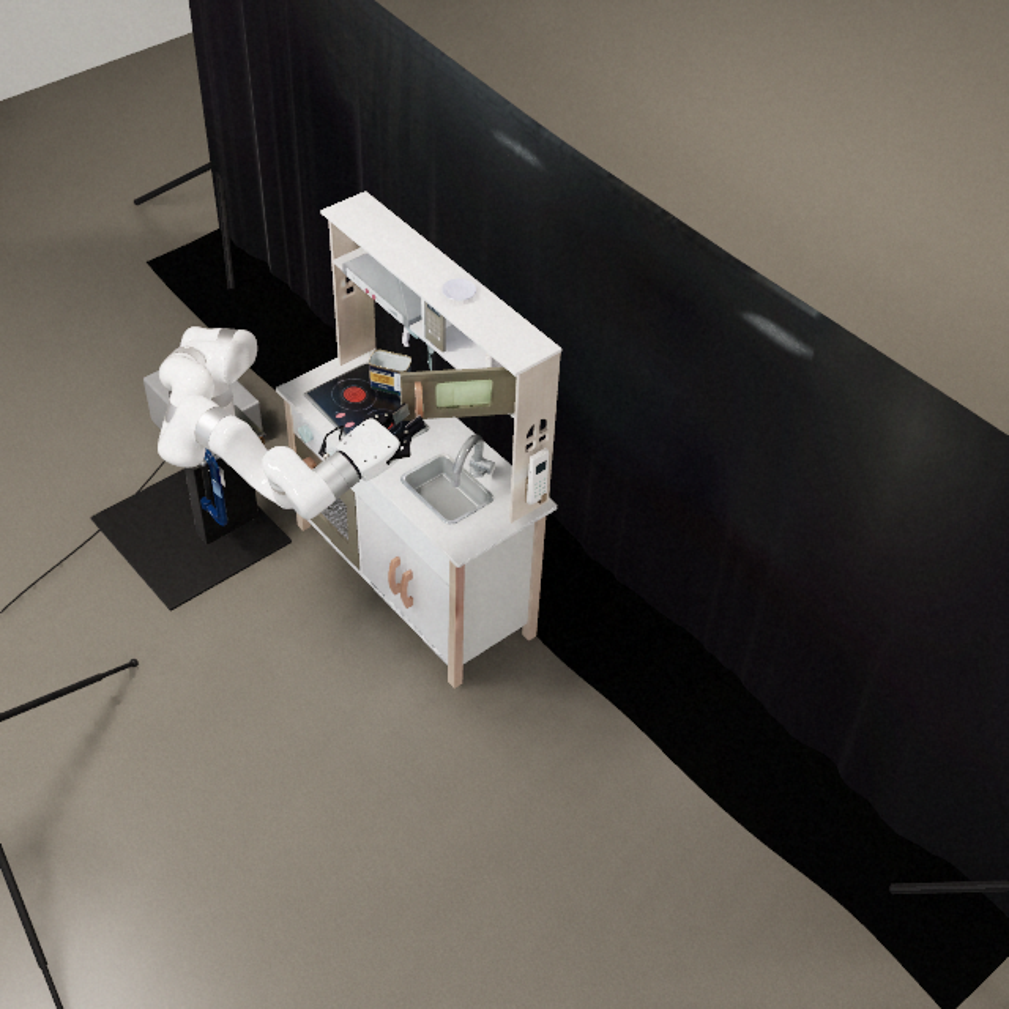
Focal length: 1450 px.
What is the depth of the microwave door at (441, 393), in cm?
293.8
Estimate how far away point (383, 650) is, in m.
3.581
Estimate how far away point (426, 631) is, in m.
3.496
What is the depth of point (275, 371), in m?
4.255
